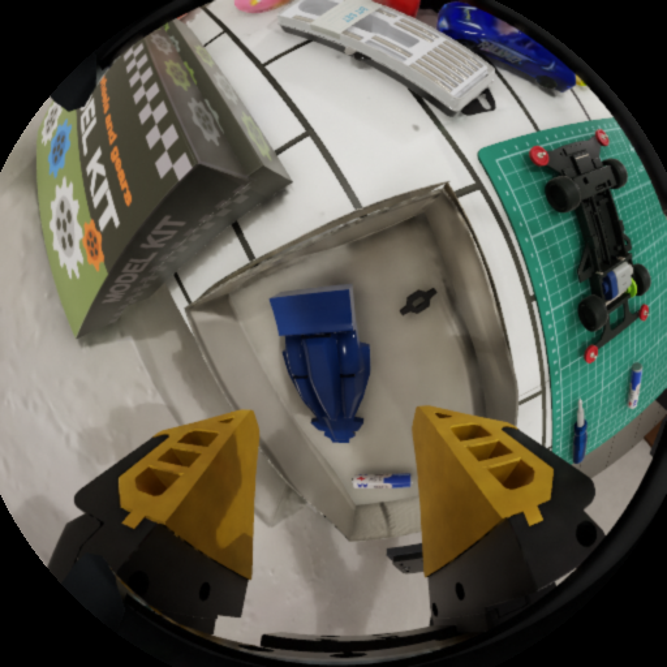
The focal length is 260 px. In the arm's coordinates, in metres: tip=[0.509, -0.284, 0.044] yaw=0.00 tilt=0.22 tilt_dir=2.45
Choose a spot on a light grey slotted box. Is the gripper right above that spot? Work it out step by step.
Light grey slotted box: at (454, 76)
Where the gripper would land: (351, 356)
Offset right in the image ≈ 0.059 m
Offset up in the image ≈ 0.163 m
Image right, in the arm's axes = (cos(yaw), sin(yaw)) = (cos(0.00), sin(0.00)) = (1.000, 0.000)
Image up, in the arm's axes = (-sin(yaw), cos(yaw)) = (0.000, 1.000)
Move = offset right * image right + offset up * image up = 0.059 * (1.000, 0.000) + 0.163 * (0.000, 1.000) = (0.059, 0.163) m
New position = tip + move = (0.509, -0.284) + (0.059, 0.163) = (0.568, -0.121) m
Length of the move = sqrt(0.059^2 + 0.163^2) = 0.173 m
Lined up (within 0.02 m)? 0.173 >= 0.02, so no
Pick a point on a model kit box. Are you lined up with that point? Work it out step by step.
Model kit box: at (125, 202)
Where the gripper would land: (351, 356)
Offset right in the image ≈ -0.082 m
Offset up in the image ≈ 0.090 m
Image right, in the arm's axes = (cos(yaw), sin(yaw)) = (cos(0.00), sin(0.00)) = (1.000, 0.000)
Image up, in the arm's axes = (-sin(yaw), cos(yaw)) = (0.000, 1.000)
Move = offset right * image right + offset up * image up = -0.082 * (1.000, 0.000) + 0.090 * (0.000, 1.000) = (-0.082, 0.090) m
New position = tip + move = (0.509, -0.284) + (-0.082, 0.090) = (0.427, -0.194) m
Length of the move = sqrt((-0.082)^2 + 0.090^2) = 0.122 m
Lined up (within 0.02 m)? 0.122 >= 0.02, so no
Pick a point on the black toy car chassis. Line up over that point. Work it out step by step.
Black toy car chassis: at (572, 193)
Where the gripper would land: (351, 356)
Offset right in the image ≈ 0.125 m
Offset up in the image ≈ 0.103 m
Image right, in the arm's axes = (cos(yaw), sin(yaw)) = (cos(0.00), sin(0.00)) = (1.000, 0.000)
Image up, in the arm's axes = (-sin(yaw), cos(yaw)) = (0.000, 1.000)
Move = offset right * image right + offset up * image up = 0.125 * (1.000, 0.000) + 0.103 * (0.000, 1.000) = (0.125, 0.103) m
New position = tip + move = (0.509, -0.284) + (0.125, 0.103) = (0.634, -0.181) m
Length of the move = sqrt(0.125^2 + 0.103^2) = 0.162 m
Lined up to begin with (within 0.02 m)? 0.162 >= 0.02, so no
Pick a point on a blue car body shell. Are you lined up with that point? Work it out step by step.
Blue car body shell: at (334, 397)
Where the gripper would land: (351, 356)
Offset right in the image ≈ -0.010 m
Offset up in the image ≈ -0.027 m
Image right, in the arm's axes = (cos(yaw), sin(yaw)) = (cos(0.00), sin(0.00)) = (1.000, 0.000)
Image up, in the arm's axes = (-sin(yaw), cos(yaw)) = (0.000, 1.000)
Move = offset right * image right + offset up * image up = -0.010 * (1.000, 0.000) + (-0.027) * (0.000, 1.000) = (-0.010, -0.027) m
New position = tip + move = (0.509, -0.284) + (-0.010, -0.027) = (0.499, -0.311) m
Length of the move = sqrt((-0.010)^2 + (-0.027)^2) = 0.029 m
Lined up (within 0.02 m)? 0.029 >= 0.02, so no
